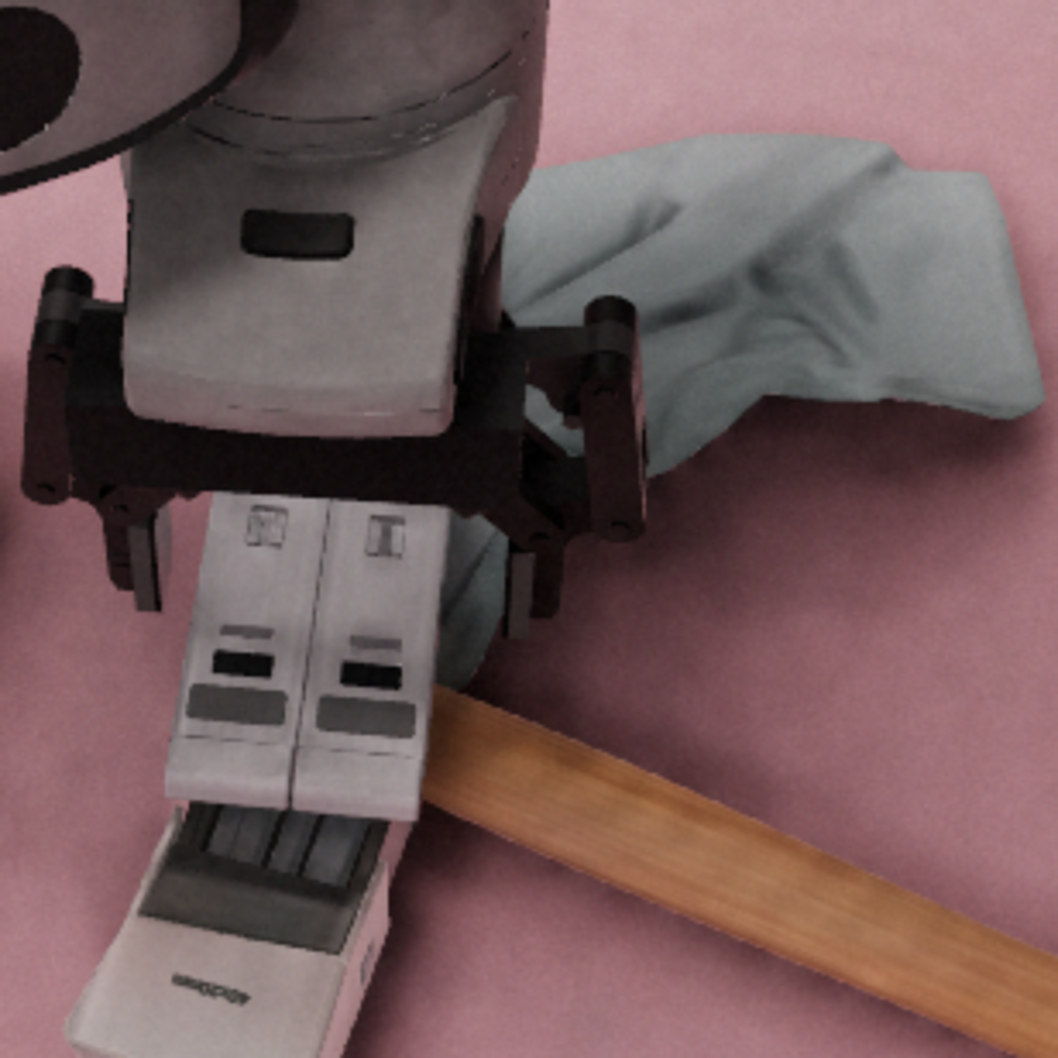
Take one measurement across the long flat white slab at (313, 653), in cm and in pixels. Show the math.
Physical span ≈ 6.1 cm
Endpoints: (189, 641), (435, 665)
Span in the image = √((435 − 189)² + (665 − 641)²) = 247 px
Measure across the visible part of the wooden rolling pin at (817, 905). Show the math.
Physical span ≈ 2.7 cm
Endpoints: (794, 961), (838, 858)
Span in the image = √((838 − 794)² + (961 − 858)²) = 112 px
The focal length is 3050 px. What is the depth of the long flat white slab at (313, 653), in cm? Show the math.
Depth = focal length × physical span / span in the image = 3050 × 6.1 / 247 = 75.3 cm
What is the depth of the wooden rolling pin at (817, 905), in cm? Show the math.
Depth = focal length × physical span / span in the image = 3050 × 2.7 / 112 = 73.5 cm
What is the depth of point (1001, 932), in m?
0.73
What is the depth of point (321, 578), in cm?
77.0
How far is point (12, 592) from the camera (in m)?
0.83
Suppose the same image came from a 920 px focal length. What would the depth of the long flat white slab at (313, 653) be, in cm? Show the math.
Depth = focal length × physical span / span in the image = 920 × 6.1 / 247 = 22.7 cm
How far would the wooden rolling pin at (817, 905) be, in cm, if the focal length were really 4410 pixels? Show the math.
Depth = focal length × physical span / span in the image = 4410 × 2.7 / 112 = 106.3 cm
